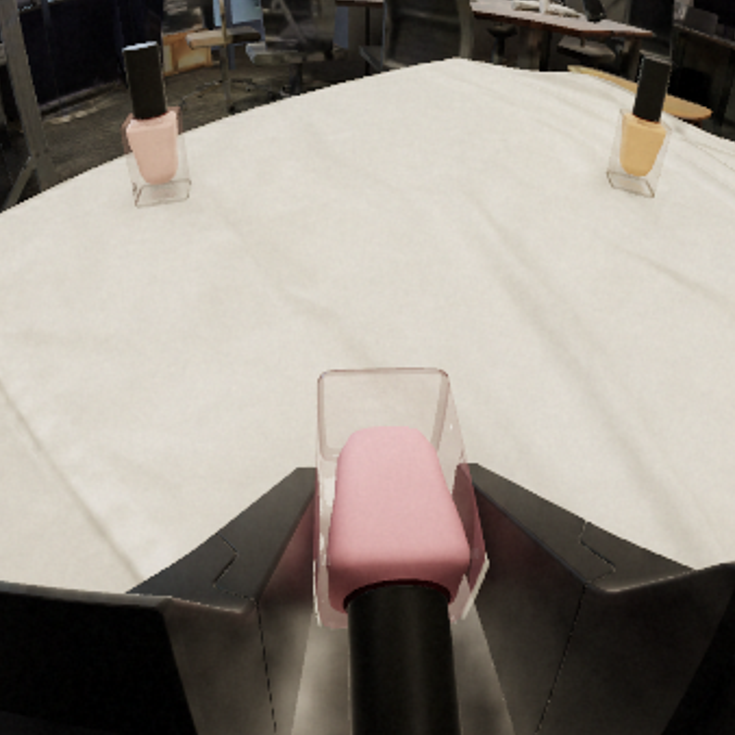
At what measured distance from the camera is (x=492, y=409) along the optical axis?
0.500 feet

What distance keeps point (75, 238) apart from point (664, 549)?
261mm

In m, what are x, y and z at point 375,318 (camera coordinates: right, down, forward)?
(0.003, -0.016, 0.186)

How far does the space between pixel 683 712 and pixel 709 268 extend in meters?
0.249

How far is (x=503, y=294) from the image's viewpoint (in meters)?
0.201

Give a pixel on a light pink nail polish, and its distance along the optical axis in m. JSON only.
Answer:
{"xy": [162, 179], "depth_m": 0.244}

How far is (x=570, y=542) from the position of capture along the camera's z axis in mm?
67

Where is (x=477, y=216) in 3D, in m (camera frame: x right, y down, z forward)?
(0.050, -0.068, 0.241)

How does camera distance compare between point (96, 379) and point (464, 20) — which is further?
point (464, 20)

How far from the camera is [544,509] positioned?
7.9cm

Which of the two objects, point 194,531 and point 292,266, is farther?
point 292,266

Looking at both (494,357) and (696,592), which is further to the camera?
(494,357)

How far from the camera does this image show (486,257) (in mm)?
220

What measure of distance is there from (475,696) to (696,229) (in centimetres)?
27.2

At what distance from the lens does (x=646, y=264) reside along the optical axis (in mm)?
222

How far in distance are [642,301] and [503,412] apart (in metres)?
0.094

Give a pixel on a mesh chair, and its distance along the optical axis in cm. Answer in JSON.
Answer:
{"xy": [451, 9], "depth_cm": 163.1}

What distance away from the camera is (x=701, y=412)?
0.159 m

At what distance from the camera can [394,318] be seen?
18.7cm
